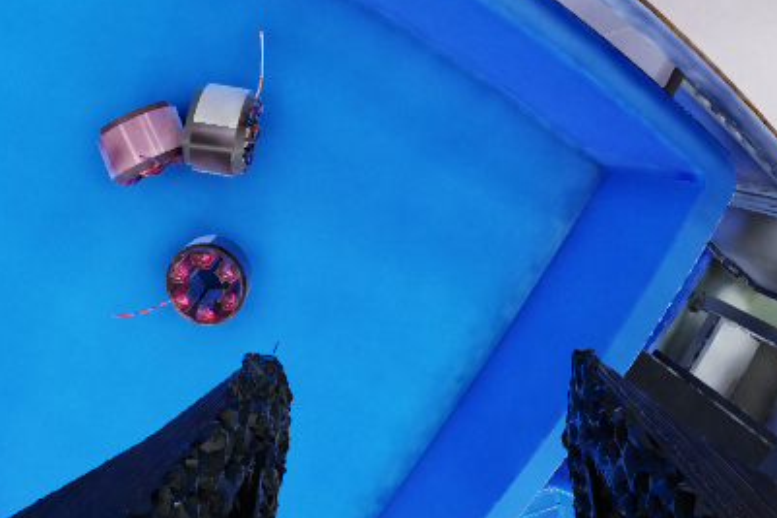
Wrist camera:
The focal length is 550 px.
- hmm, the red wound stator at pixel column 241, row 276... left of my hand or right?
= left
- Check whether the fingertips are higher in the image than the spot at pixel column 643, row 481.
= yes
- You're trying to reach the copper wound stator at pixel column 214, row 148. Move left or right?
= left
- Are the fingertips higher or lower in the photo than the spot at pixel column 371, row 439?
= higher
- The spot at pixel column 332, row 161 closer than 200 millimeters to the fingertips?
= yes
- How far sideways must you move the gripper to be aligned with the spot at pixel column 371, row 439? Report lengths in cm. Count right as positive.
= -2.9
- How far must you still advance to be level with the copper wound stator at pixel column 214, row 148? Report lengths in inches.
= 4.4
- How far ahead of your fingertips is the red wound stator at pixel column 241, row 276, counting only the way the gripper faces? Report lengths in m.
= 0.109
